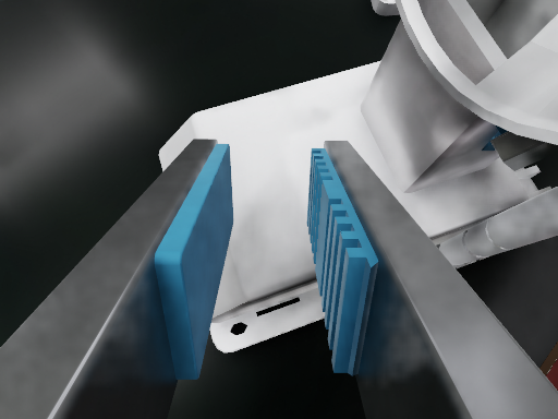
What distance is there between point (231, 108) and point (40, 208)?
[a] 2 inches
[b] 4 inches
[b] 4 inches
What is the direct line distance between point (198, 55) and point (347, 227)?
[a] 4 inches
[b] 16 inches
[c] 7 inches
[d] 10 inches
[c] 7 inches
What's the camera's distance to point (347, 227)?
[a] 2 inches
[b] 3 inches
[a] 2 inches
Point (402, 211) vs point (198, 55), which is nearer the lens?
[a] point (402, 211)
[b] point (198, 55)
[a] point (402, 211)
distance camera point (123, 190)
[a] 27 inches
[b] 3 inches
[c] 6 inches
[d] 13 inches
[c] 6 inches
